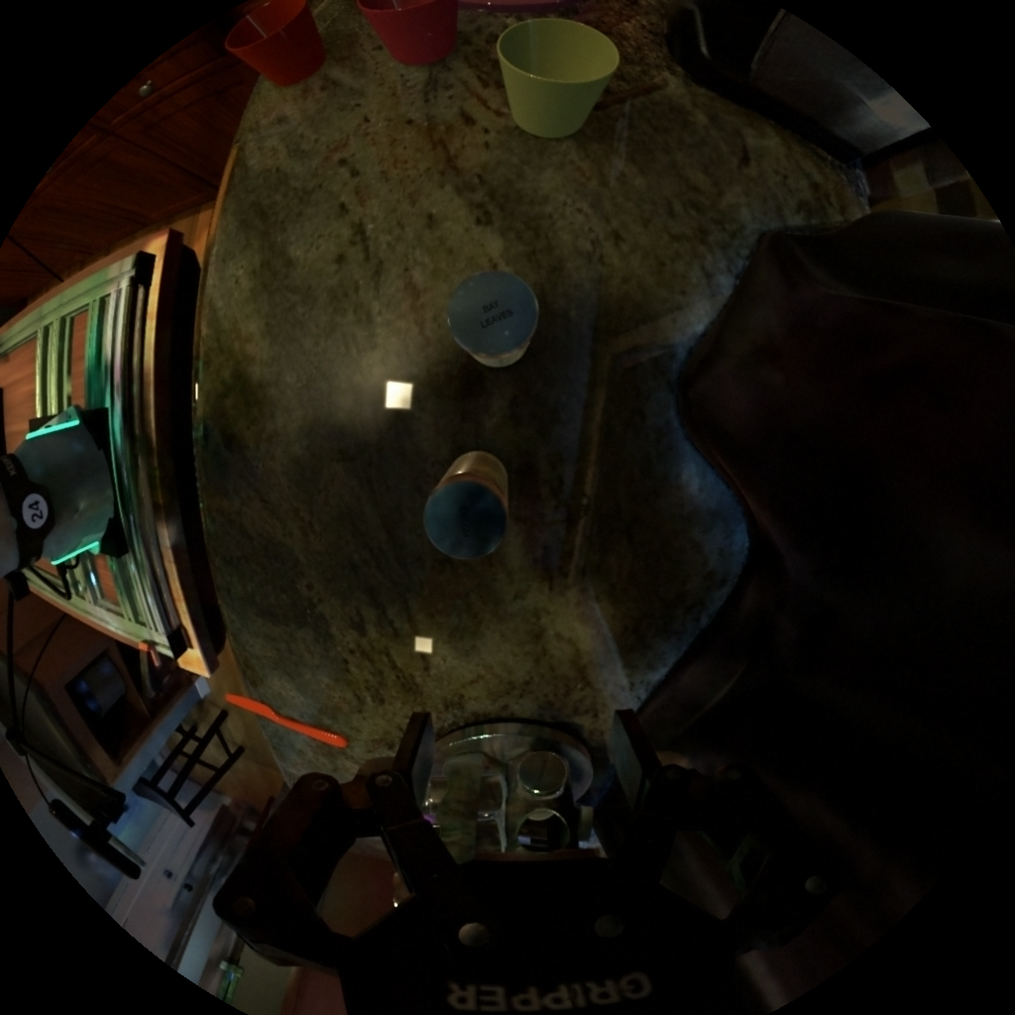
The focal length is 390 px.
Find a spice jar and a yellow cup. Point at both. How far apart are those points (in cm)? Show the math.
Spice jar: pixel (478, 523), depth ~ 20.2 cm
Yellow cup: pixel (543, 74), depth ~ 16.6 cm
Difference across the image ~ 33.9 cm
Depth difference = 20.2 - 16.6 = 3.6 cm
Distance = sqrt(difference across the image**2 + depth difference**2) = sqrt(33.9**2 + 3.6**2) = 34.1 cm
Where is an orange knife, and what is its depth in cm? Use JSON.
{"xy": [235, 700], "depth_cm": 36.9}
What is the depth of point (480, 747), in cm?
34.5
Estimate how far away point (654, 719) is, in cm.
34.4
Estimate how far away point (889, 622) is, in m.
0.170
